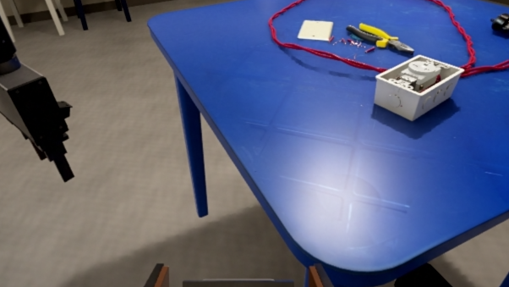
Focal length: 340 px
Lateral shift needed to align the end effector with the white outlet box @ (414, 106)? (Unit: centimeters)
Right by 23.2 centimeters
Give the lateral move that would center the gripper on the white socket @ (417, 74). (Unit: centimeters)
Right by 24.5 centimeters
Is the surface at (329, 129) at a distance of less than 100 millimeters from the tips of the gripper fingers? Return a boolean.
False
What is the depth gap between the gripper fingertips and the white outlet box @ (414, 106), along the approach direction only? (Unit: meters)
Approx. 0.274 meters
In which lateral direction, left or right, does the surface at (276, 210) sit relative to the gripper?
Right
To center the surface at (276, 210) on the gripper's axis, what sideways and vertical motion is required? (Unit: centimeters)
Right by 3.9 centimeters, down by 2.3 centimeters
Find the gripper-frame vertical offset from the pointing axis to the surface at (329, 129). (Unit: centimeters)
Up by 4.6 centimeters
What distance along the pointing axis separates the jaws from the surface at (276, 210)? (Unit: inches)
Approx. 6.4 inches
